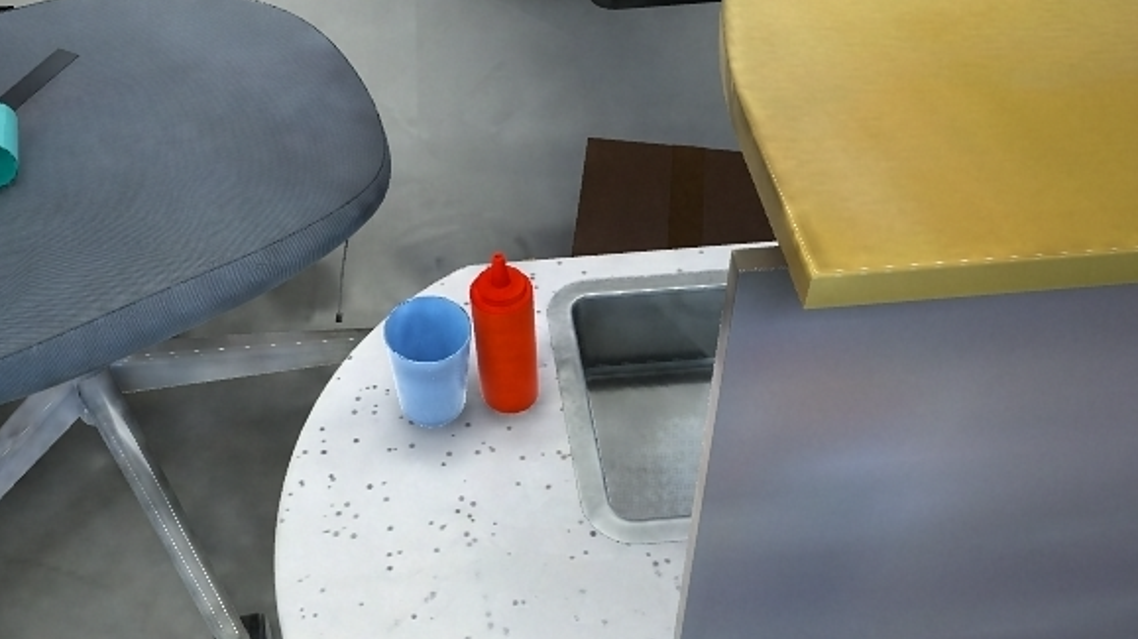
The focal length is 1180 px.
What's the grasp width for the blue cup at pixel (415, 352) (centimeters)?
4.4 cm
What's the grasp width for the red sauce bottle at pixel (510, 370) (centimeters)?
3.4 cm
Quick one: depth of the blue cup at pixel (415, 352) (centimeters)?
69.1 cm
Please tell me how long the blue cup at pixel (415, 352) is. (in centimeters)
7.6 cm
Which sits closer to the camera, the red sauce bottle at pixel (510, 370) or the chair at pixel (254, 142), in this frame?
the red sauce bottle
